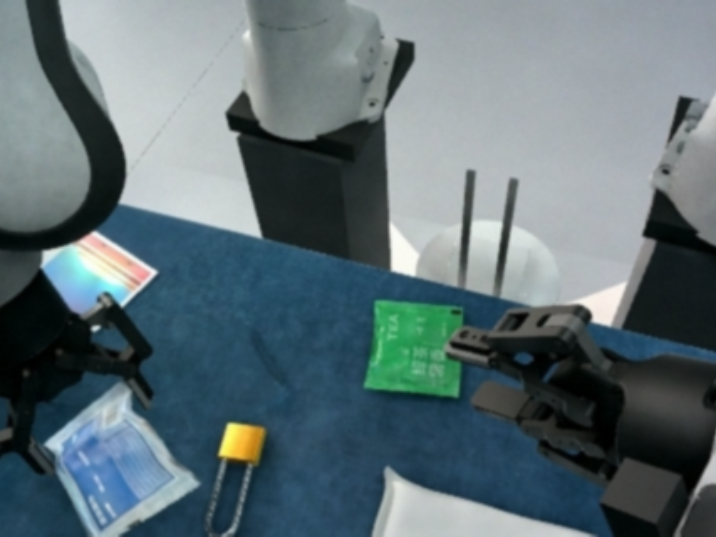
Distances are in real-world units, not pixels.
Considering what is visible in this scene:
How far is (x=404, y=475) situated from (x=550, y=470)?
124 mm

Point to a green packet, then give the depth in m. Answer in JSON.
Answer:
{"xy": [398, 346], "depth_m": 0.704}

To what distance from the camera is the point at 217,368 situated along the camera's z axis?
2.335 ft

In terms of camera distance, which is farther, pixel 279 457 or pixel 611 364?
pixel 279 457

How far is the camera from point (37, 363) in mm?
541

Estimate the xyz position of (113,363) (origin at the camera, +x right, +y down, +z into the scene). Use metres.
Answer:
(-0.191, 0.074, 0.575)

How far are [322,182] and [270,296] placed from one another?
0.677ft

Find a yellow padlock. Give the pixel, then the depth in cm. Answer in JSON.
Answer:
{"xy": [245, 443], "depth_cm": 64.8}

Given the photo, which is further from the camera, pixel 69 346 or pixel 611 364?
pixel 69 346

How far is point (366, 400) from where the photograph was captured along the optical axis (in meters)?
0.68

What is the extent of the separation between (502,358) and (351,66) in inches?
19.43

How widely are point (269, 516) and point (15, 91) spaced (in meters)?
0.41

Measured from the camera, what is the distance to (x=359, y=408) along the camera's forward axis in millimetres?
677

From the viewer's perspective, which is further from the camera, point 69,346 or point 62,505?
point 62,505

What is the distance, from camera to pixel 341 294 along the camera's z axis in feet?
2.48

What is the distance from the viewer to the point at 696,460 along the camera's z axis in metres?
0.33

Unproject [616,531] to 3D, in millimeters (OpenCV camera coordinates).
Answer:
(112, 114, 322)

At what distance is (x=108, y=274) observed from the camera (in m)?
0.79

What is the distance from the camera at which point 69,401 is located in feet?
2.29
